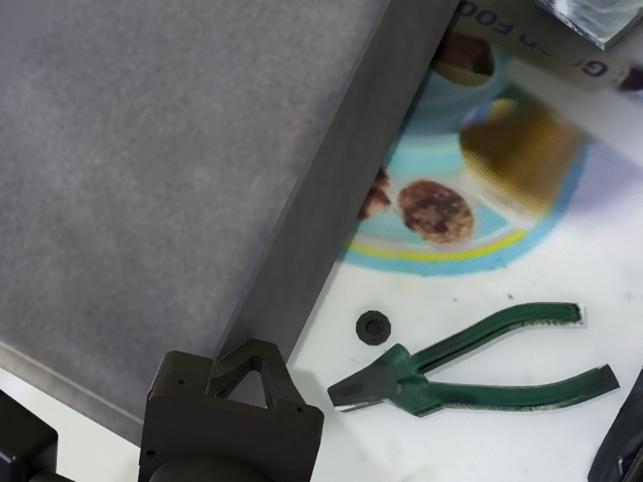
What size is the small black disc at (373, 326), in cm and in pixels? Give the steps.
Physical size ~ 1.9 cm
Opposite edges: (373, 310), (373, 345)
Size in pixels = 345 - 310 = 35 px
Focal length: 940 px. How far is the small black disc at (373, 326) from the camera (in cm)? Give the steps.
Distance from the camera = focal length * physical size / size in pixels = 940 * 1.9 / 35 = 51.0 cm
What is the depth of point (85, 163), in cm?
47.5
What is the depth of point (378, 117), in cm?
48.9
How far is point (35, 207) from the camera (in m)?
0.478
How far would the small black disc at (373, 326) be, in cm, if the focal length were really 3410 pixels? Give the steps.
Distance from the camera = focal length * physical size / size in pixels = 3410 * 1.9 / 35 = 185.1 cm
